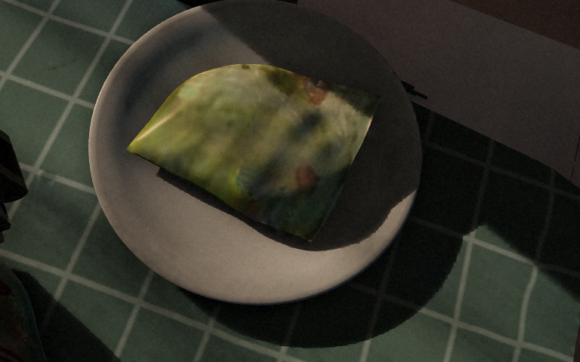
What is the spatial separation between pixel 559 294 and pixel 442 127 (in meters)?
0.116

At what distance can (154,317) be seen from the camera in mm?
302

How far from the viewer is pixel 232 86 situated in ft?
1.046

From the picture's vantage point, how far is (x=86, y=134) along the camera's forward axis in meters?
0.329

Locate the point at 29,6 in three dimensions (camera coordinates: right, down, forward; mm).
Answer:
(-157, -105, 352)

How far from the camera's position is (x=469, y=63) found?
3.855 feet

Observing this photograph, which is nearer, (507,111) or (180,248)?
(180,248)

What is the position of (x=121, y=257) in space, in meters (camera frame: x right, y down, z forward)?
(-0.089, 0.041, 0.309)

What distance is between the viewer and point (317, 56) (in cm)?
35.7

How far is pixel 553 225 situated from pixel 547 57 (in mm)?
977

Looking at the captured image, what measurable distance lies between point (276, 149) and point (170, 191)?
0.209 feet

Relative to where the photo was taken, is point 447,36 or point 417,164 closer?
point 417,164

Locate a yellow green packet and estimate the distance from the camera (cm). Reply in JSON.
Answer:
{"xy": [259, 143], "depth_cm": 30.9}

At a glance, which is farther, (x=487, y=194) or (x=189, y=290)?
(x=487, y=194)

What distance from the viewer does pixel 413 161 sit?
0.334 m

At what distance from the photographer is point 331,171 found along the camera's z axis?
0.314 meters

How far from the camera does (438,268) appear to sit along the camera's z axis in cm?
32.6

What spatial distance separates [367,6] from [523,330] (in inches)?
38.58
